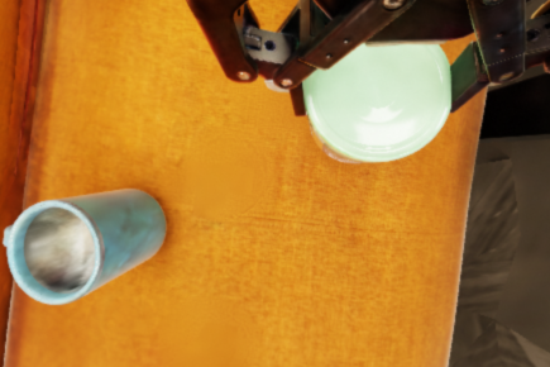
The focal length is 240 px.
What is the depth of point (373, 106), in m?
0.140
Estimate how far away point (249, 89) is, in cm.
26.8
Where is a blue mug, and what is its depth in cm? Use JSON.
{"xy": [80, 252], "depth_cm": 24.3}
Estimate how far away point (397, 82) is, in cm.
14.0
